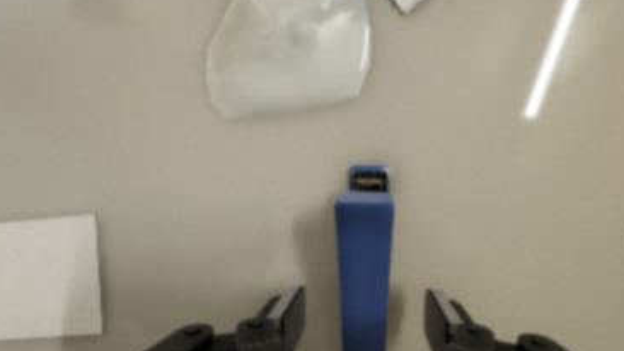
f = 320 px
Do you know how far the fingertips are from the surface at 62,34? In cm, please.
20.1 centimeters
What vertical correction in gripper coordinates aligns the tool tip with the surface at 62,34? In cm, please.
up: 13.1 centimeters
